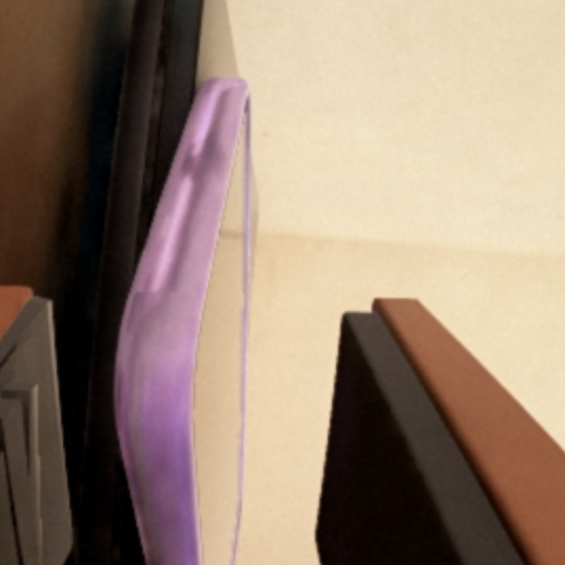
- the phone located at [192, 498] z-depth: 0.087 m
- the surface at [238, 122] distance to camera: 0.113 m
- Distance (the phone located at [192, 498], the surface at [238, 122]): 0.060 m
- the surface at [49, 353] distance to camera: 0.056 m
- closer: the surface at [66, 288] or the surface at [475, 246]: the surface at [66, 288]
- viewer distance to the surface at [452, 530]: 0.032 m
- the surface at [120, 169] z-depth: 0.122 m
